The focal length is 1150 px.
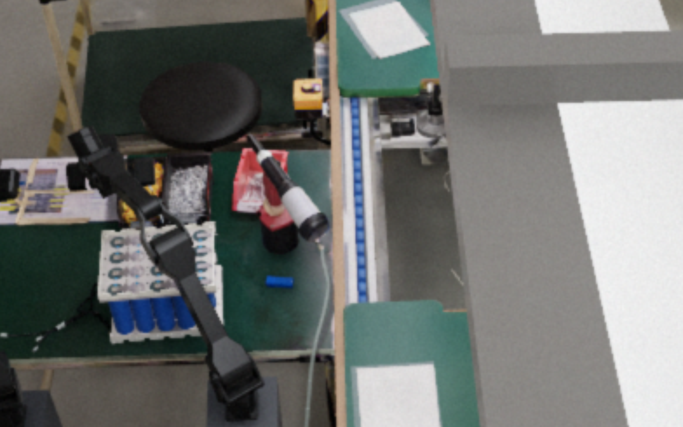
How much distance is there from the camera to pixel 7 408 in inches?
87.10

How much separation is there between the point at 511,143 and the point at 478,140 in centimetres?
2.6

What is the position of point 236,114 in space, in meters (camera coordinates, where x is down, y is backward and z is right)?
(-0.273, -3.185, -0.290)

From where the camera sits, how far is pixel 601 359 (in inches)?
29.77

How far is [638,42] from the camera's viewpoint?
92.2 centimetres

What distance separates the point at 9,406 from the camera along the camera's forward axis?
220.0 cm

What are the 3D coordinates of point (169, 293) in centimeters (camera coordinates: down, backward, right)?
(16.0, -229.7, -34.2)

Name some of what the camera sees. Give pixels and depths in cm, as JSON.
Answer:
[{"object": "white paper sheet", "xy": [380, 394], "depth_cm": 223.7}]

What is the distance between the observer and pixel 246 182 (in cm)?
271.0

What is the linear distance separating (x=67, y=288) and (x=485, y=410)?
1.902 metres

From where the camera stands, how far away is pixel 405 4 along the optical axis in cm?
311.2

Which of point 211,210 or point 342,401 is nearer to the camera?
point 342,401

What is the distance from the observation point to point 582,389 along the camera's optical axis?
0.740m

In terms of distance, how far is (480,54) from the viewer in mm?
915

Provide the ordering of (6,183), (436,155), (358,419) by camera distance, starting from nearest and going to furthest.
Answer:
1. (358,419)
2. (6,183)
3. (436,155)

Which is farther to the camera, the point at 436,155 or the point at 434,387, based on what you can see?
the point at 436,155

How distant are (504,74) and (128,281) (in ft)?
5.047

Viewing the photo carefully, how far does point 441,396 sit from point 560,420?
152.7 centimetres
